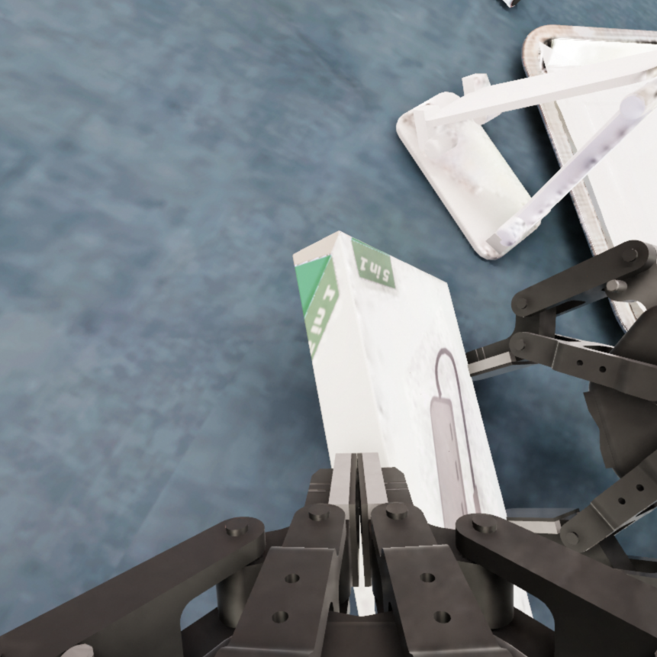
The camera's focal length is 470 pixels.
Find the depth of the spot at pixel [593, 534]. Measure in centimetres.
That's 19.3 centimetres.

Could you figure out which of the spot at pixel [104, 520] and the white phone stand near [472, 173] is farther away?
I'd go with the white phone stand near [472, 173].

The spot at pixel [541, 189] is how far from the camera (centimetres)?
About 26.9 centimetres.

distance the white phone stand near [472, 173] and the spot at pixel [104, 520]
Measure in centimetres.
The distance is about 28.2 centimetres.

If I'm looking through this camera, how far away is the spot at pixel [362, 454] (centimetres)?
It's roughly 14.7 centimetres from the lens.

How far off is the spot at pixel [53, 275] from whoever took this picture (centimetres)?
That's 22.7 centimetres.

